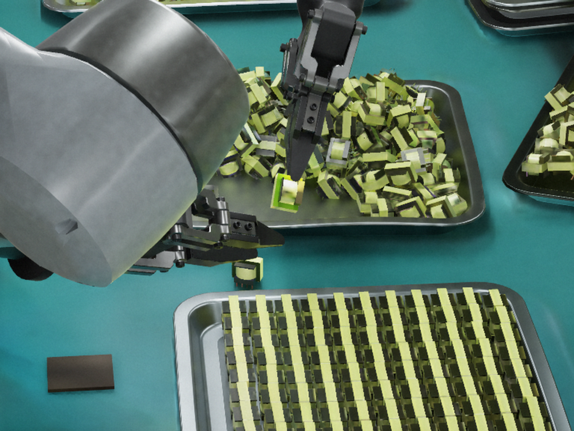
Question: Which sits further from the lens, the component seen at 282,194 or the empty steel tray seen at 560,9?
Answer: the empty steel tray

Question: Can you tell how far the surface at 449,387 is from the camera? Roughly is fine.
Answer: 5 ft

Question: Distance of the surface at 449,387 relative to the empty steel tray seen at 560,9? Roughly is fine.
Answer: 2 ft

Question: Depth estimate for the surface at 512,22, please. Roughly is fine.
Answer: 7 ft

